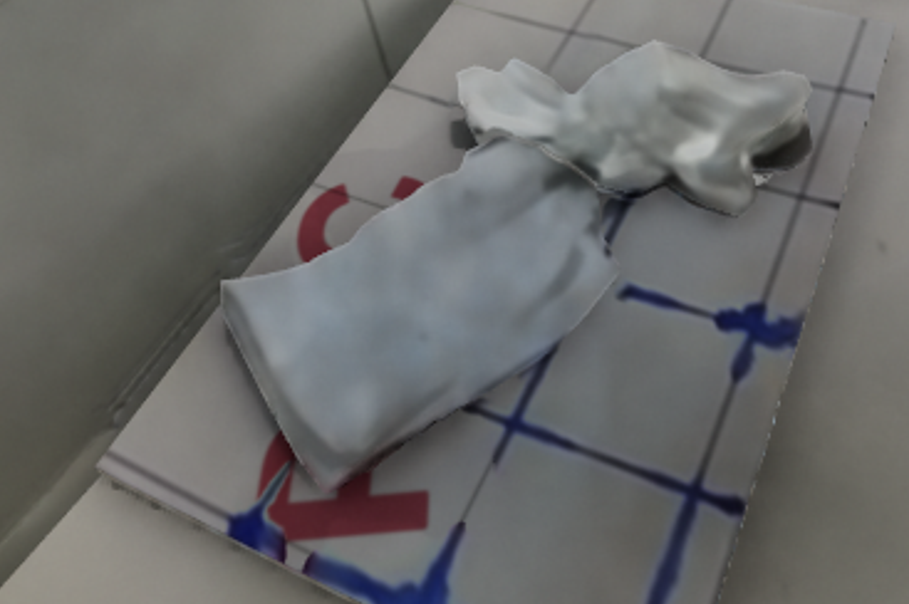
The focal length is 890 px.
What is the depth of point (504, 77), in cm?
17.9
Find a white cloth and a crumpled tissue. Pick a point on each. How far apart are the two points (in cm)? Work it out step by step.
White cloth: at (449, 300), depth ≈ 15.5 cm
Crumpled tissue: at (672, 129), depth ≈ 16.9 cm
Offset across the image ≈ 5.1 cm
Depth offset = 16.9 − 15.5 = 1.4 cm
Straight-line distance = √(offset across the image² + depth offset²) = √(5.1² + 1.4²) = 5.3 cm
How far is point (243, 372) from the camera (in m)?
0.16
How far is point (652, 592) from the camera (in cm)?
12.6
